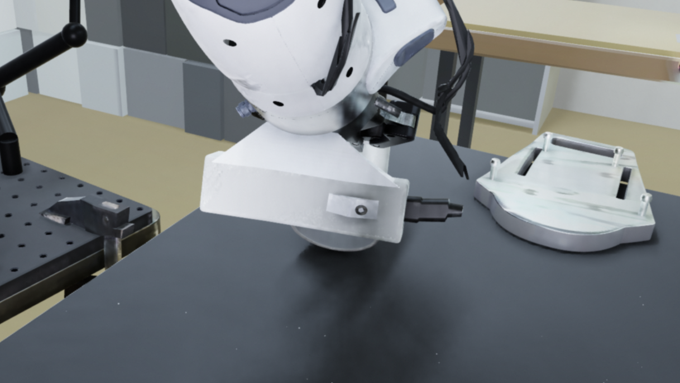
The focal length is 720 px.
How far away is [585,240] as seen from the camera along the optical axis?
0.71m

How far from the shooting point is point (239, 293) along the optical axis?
0.61 m

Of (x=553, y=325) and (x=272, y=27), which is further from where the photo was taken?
(x=553, y=325)

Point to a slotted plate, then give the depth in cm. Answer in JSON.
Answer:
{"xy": [575, 197], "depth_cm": 78.2}

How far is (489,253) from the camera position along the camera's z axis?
70.3 centimetres

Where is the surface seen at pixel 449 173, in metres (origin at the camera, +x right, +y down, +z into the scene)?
(0.133, -0.022, 0.871)

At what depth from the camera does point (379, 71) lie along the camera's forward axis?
0.42 m

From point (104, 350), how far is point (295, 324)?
0.15 m

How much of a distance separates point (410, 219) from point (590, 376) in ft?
0.71

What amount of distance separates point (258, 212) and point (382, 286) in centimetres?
21.5

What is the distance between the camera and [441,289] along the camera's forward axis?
0.64 meters

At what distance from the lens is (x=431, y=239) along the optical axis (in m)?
0.72

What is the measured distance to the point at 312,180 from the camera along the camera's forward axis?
447 millimetres

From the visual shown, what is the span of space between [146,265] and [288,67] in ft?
1.19

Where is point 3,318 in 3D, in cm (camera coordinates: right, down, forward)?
(-29.2, 11.0, 61.9)

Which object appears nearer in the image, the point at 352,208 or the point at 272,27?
the point at 272,27

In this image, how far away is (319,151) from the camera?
0.45m

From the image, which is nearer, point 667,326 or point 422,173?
point 667,326
